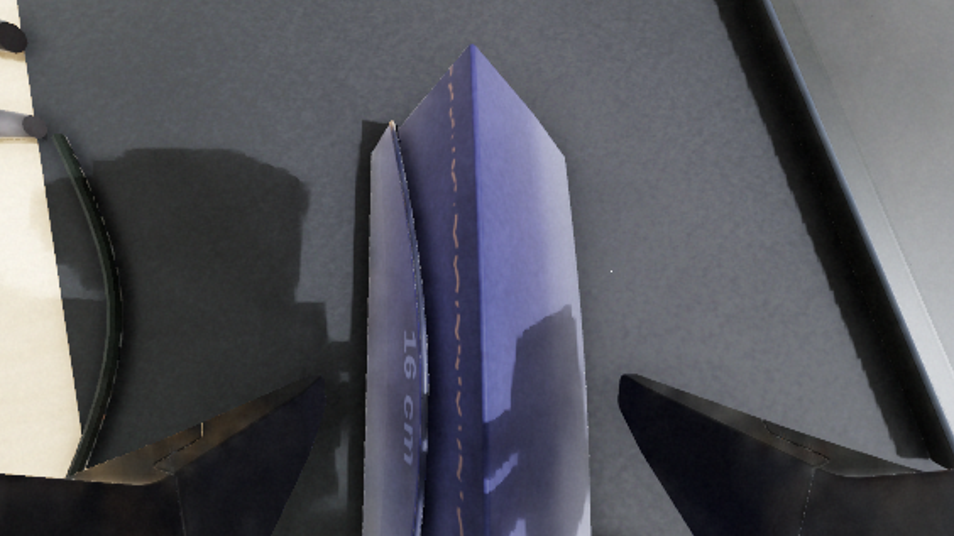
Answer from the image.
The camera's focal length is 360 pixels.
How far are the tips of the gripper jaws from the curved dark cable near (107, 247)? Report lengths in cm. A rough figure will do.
14 centimeters from the fingertips.

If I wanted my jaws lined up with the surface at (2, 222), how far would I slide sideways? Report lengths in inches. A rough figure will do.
7 inches to the left.

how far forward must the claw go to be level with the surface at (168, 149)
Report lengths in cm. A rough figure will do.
5 centimeters in the pointing direction.

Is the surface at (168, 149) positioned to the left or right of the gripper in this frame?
Left for the surface at (168, 149).

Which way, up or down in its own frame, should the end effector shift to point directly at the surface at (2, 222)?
It's up.

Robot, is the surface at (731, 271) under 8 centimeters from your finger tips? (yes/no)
no

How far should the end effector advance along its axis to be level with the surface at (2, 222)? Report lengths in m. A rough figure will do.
Something like 0.04 meters.

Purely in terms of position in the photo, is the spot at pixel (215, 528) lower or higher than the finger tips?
In the photo, the spot at pixel (215, 528) appears lower than the finger tips.

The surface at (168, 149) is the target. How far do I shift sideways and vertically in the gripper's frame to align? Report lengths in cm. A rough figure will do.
Shift 11 centimeters to the left and 7 centimeters up.

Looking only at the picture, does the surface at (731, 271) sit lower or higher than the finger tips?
In the picture, the surface at (731, 271) appears higher than the finger tips.

